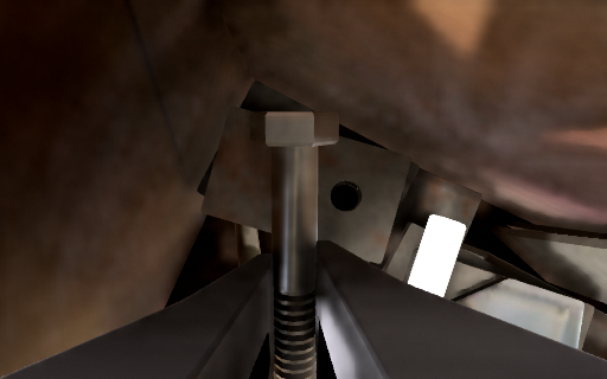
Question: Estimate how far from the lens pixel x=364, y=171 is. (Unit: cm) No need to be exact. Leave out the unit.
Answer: 13

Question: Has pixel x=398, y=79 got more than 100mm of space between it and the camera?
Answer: No

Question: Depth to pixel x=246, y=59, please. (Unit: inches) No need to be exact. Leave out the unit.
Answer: 5

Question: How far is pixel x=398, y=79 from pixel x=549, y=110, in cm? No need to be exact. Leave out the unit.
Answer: 3

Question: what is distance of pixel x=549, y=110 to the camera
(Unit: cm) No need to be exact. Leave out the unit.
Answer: 7

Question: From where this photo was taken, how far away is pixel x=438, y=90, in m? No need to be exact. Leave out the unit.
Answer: 0.08

